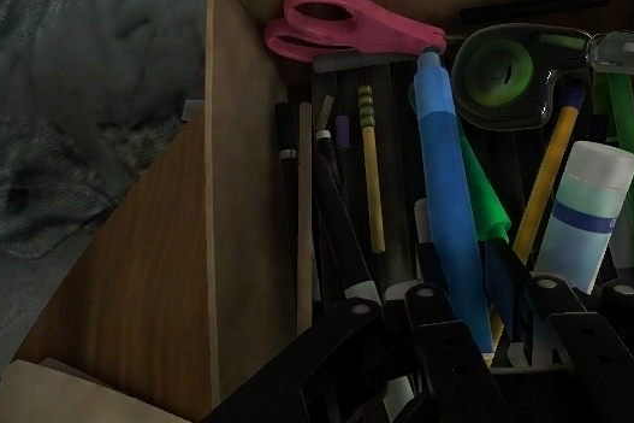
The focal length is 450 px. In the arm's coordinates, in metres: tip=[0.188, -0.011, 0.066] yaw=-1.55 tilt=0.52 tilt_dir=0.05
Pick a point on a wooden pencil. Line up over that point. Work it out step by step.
Wooden pencil: at (303, 247)
Spot straight below the gripper: (456, 265)
Gap right in the image ≈ -0.061 m
Gap up in the image ≈ 0.011 m
Image right, in the arm's axes = (cos(yaw), sin(yaw)) = (cos(-1.55), sin(-1.55)) = (0.021, -1.000)
Image up, in the arm's axes = (-sin(yaw), cos(yaw)) = (1.000, 0.021)
Move = gap right × image right + gap up × image up = -0.061 × (0.021, -1.000) + 0.011 × (1.000, 0.021) = (0.010, 0.061) m
Goal = tip + move = (0.188, -0.011) + (0.010, 0.061) = (0.198, 0.050) m
Distance to move = √(0.010² + 0.061²) = 0.062 m
Already lined up (within 0.02 m)? 0.062 ≥ 0.02, so no
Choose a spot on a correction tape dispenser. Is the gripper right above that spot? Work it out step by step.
Correction tape dispenser: at (484, 86)
Spot straight below the gripper: (456, 265)
Gap right in the image ≈ 0.022 m
Gap up in the image ≈ 0.080 m
Image right, in the arm's axes = (cos(yaw), sin(yaw)) = (cos(-1.55), sin(-1.55)) = (0.021, -1.000)
Image up, in the arm's axes = (-sin(yaw), cos(yaw)) = (1.000, 0.021)
Move = gap right × image right + gap up × image up = 0.022 × (0.021, -1.000) + 0.080 × (1.000, 0.021) = (0.080, -0.020) m
Goal = tip + move = (0.188, -0.011) + (0.080, -0.020) = (0.268, -0.031) m
Distance to move = √(0.080² + (-0.020)²) = 0.082 m
Lined up (within 0.02 m)? 0.082 ≥ 0.02, so no
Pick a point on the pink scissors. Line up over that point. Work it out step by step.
Pink scissors: at (373, 28)
Spot straight below the gripper: (456, 265)
Gap right in the image ≈ -0.027 m
Gap up in the image ≈ 0.108 m
Image right, in the arm's axes = (cos(yaw), sin(yaw)) = (cos(-1.55), sin(-1.55)) = (0.021, -1.000)
Image up, in the arm's axes = (-sin(yaw), cos(yaw)) = (1.000, 0.021)
Move = gap right × image right + gap up × image up = -0.027 × (0.021, -1.000) + 0.108 × (1.000, 0.021) = (0.107, 0.029) m
Goal = tip + move = (0.188, -0.011) + (0.107, 0.029) = (0.295, 0.018) m
Distance to move = √(0.107² + 0.029²) = 0.111 m
Already lined up (within 0.02 m)? 0.111 ≥ 0.02, so no
